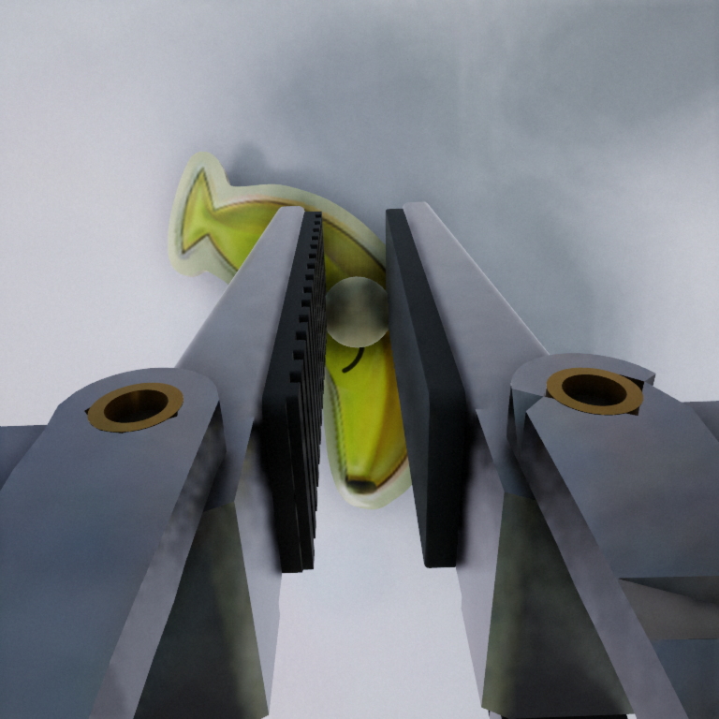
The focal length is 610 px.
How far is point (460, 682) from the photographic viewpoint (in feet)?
0.498

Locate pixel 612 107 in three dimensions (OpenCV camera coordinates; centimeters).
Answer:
(6.1, -6.1, 14.6)

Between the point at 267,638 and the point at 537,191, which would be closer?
the point at 267,638

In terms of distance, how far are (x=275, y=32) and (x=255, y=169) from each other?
33 mm

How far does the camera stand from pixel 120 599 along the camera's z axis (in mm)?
26

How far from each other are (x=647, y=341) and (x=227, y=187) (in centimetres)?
10.5

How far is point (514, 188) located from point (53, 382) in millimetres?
122

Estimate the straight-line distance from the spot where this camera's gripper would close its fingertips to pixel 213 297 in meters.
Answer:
0.054

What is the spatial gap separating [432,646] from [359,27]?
153mm

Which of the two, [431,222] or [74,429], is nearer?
[74,429]

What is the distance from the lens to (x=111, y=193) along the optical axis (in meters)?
0.148

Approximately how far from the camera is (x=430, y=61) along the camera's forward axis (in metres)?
0.146

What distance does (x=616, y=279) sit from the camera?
0.148m

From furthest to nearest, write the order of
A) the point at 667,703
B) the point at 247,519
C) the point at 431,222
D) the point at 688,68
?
the point at 688,68
the point at 431,222
the point at 247,519
the point at 667,703

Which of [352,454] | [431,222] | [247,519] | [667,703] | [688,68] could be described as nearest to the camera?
[667,703]

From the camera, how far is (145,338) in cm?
15.0

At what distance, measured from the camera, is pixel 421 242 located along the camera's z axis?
8.5 centimetres

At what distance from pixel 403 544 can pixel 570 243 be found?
84 millimetres

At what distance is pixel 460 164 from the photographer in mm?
147

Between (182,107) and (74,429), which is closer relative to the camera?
(74,429)

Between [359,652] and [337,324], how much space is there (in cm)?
9.2

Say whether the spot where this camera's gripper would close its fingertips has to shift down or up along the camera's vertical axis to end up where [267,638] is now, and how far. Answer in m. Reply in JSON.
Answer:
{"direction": "down", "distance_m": 0.039}

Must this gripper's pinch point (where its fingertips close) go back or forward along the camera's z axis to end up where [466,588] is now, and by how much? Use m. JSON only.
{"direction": "back", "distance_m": 0.055}

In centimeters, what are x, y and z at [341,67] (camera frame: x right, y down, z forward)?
(-0.4, -7.0, 14.6)

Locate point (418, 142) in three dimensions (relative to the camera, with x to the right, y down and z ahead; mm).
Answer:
(14, -52, 147)

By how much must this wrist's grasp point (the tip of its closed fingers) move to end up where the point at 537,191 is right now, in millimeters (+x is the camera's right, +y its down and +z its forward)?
(44, -25, 39)

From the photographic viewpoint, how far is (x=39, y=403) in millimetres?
150
